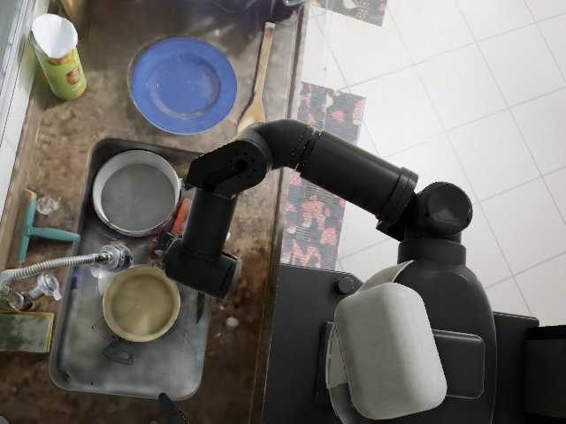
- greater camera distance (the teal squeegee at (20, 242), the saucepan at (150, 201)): saucepan
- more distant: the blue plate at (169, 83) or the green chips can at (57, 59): blue plate
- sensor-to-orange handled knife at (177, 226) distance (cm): 143
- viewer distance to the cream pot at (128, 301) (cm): 138
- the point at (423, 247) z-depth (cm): 90
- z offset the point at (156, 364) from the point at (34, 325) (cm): 19
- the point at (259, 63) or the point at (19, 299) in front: point at (19, 299)
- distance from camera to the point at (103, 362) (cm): 135
